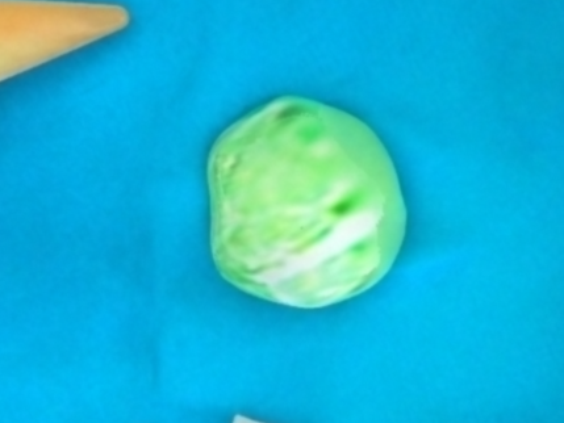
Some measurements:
[request] Work out how far the green cabbage toy located at column 303, row 221 is from the camera's viewpoint. A rough figure will do. Reply in plain English.
[reply] The green cabbage toy located at column 303, row 221 has a depth from the camera of 14 centimeters.
[request] From this vantage point, how far off is pixel column 458, row 130? A rough figure will do. Reply in plain English.
[reply] The camera's distance to pixel column 458, row 130 comes out to 16 centimeters.
[request] what is distance of the ice cream cone toy located at column 17, row 38 to the camera
A rough figure will do. Reply in plain English.
[reply] The estimated depth of the ice cream cone toy located at column 17, row 38 from the camera is 15 centimeters.
[request] Please determine how far apart the green cabbage toy located at column 303, row 221 and pixel column 540, row 11 are. A rough figure will do. Reply in plain English.
[reply] The distance separating the green cabbage toy located at column 303, row 221 and pixel column 540, row 11 is roughly 10 centimeters.
